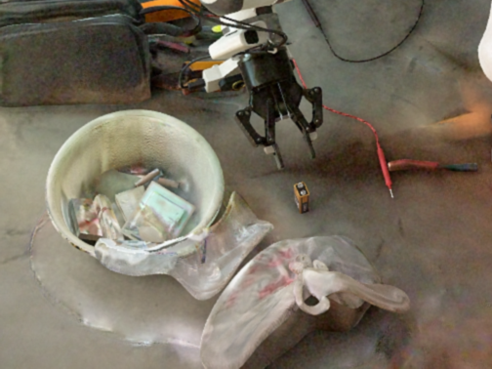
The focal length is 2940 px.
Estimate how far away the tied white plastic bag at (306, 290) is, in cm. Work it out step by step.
Real span ≈ 27.2 cm
Edges: (203, 331), (373, 264)
Span in pixels = sqrt((373 - 203)^2 + (331 - 264)^2) = 183 px
Depth = focal length * real span / span in pixels = 2940 * 27.2 / 183 = 437.0 cm
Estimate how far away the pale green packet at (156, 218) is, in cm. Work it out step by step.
Real span ≈ 7.8 cm
Edges: (135, 206), (179, 233)
Span in pixels = sqrt((179 - 135)^2 + (233 - 206)^2) = 52 px
Depth = focal length * real span / span in pixels = 2940 * 7.8 / 52 = 441.0 cm
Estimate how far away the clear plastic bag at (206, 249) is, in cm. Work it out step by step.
Real span ≈ 22.4 cm
Edges: (133, 276), (273, 226)
Span in pixels = sqrt((273 - 133)^2 + (276 - 226)^2) = 149 px
Depth = focal length * real span / span in pixels = 2940 * 22.4 / 149 = 442.0 cm
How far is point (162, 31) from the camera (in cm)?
454.9
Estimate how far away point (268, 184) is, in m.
4.520
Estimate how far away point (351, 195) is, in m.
4.509
